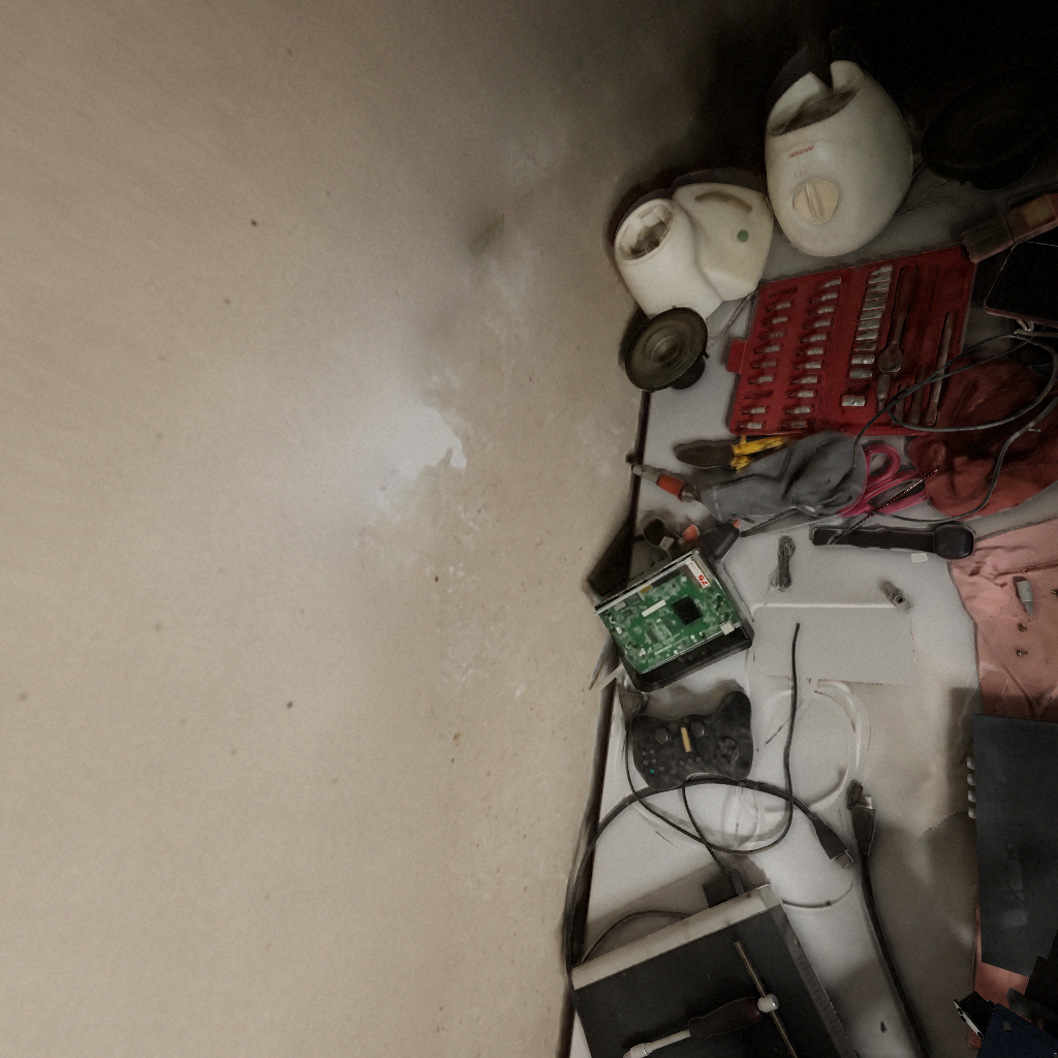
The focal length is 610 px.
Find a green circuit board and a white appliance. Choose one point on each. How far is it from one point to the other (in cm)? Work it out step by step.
Green circuit board: at (681, 596), depth: about 76.9 cm
White appliance: at (856, 153), depth: about 71.2 cm
Difference across the image: about 55.9 cm
Depth difference = 76.9 - 71.2 = 5.7 cm
Straight-line distance = sqrt(difference across the image^2 + depth difference^2) = sqrt(55.9^2 + 5.7^2) = 56.2 cm
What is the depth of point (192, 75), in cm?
53.9
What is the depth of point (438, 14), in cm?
77.5
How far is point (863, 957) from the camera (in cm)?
58.5
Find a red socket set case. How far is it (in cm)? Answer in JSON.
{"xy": [810, 310], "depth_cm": 83.4}
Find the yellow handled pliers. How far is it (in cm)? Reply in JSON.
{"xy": [707, 456], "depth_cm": 86.1}
